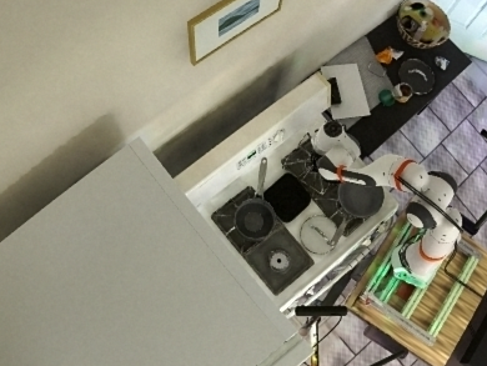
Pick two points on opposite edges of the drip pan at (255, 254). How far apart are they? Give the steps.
Real span ≈ 22.3 cm
Opposite edges: (258, 277), (298, 243)
Span in pixels = √((298 − 258)² + (277 − 243)²) = 52 px
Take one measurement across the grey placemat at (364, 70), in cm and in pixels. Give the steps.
Real span ≈ 30.3 cm
Opposite edges: (343, 49), (383, 89)
Span in pixels = √((383 − 343)² + (89 − 49)²) = 57 px
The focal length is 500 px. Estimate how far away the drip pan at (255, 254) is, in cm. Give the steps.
Distance = focal length × real span / span in pixels = 500 × 22.3 / 52 = 214.4 cm
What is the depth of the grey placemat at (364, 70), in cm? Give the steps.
Distance = focal length × real span / span in pixels = 500 × 30.3 / 57 = 265.8 cm
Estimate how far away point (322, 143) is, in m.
1.855
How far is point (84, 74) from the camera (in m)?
1.136
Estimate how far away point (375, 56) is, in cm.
258.4
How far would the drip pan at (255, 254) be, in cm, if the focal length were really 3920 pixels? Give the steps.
Distance = focal length × real span / span in pixels = 3920 × 22.3 / 52 = 1681.1 cm
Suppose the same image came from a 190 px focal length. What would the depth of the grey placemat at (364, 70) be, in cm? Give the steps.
Distance = focal length × real span / span in pixels = 190 × 30.3 / 57 = 101.0 cm
